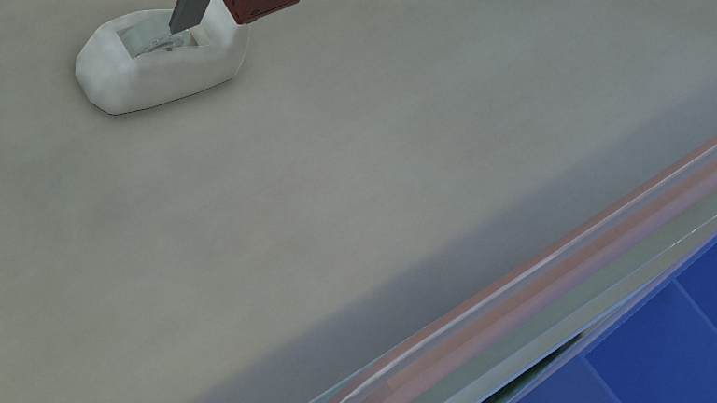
lens-to-point <171, 76> distance (mm): 1168
estimated depth of the pink desk screen at <399, 390> (mm): 793
point <701, 304> depth from viewpoint (mm): 1019
